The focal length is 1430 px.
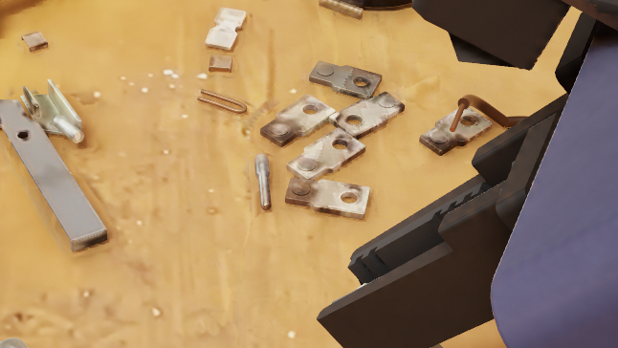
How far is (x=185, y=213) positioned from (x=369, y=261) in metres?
0.154

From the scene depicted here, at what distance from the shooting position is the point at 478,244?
0.252 m

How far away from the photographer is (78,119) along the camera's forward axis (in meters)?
0.449

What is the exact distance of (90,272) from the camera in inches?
16.30

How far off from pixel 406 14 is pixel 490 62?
0.283 meters

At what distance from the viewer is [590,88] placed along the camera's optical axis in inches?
8.64

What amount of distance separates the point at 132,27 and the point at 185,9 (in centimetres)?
2.2

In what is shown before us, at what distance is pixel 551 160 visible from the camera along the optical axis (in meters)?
0.207

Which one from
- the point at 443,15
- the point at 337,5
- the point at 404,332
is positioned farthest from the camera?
the point at 337,5

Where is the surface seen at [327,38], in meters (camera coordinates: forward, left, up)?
(0.505, -0.007, 0.048)

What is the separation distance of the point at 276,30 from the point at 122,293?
137mm

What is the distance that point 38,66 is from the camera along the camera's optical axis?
0.484 metres

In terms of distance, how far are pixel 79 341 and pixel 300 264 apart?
2.74 inches

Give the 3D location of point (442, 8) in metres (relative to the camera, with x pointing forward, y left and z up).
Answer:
(0.232, -0.022, 0.027)

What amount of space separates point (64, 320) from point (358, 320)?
147mm

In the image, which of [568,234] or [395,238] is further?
[395,238]

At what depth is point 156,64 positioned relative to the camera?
0.489m

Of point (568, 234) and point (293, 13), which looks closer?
point (568, 234)

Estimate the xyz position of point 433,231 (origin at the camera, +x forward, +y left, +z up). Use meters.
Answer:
(0.279, -0.024, -0.011)

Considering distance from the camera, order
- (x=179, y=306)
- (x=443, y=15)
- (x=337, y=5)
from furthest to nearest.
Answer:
(x=337, y=5), (x=179, y=306), (x=443, y=15)

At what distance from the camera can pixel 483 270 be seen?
25.5cm

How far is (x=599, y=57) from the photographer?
22.8 centimetres

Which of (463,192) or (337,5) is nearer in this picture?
(463,192)
